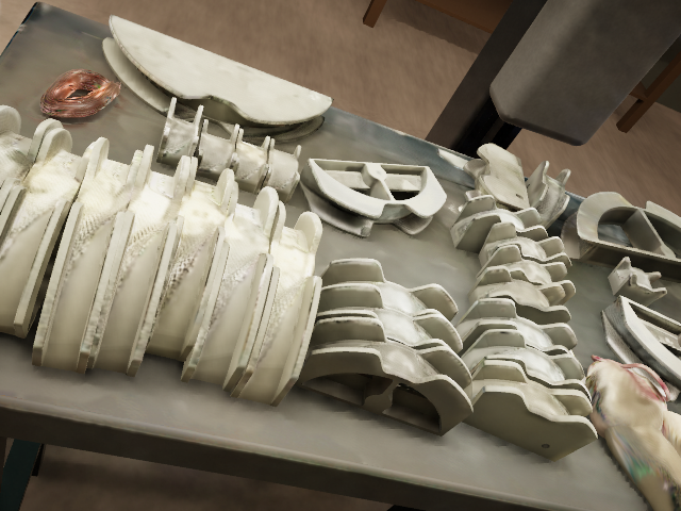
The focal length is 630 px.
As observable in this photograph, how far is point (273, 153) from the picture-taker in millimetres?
597

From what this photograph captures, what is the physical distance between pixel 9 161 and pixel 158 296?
5.39 inches

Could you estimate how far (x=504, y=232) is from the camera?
640mm

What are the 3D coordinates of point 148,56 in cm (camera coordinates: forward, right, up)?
(60.8, -18.6, 19.2)

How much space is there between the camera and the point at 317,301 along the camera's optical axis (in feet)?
1.390

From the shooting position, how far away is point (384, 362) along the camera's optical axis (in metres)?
0.449

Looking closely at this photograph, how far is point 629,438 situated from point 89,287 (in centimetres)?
45.2

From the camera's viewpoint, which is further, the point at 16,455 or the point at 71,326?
the point at 16,455

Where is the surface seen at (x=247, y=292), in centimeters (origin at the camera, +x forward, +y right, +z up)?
(43.4, -6.4, -2.5)

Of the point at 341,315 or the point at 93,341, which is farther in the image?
the point at 341,315

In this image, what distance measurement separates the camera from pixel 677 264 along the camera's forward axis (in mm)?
781

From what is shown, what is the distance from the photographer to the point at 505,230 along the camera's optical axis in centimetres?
63.8

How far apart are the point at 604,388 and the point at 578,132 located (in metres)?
0.515

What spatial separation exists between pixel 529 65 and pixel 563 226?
0.259 meters

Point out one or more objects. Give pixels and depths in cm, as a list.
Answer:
- solid former (533, 412): 48.5 cm
- flanged curved former (90, 258): 39.4 cm

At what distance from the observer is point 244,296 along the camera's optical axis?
17.02 inches

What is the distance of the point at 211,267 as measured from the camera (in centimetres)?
41.3

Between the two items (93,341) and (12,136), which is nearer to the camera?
(93,341)
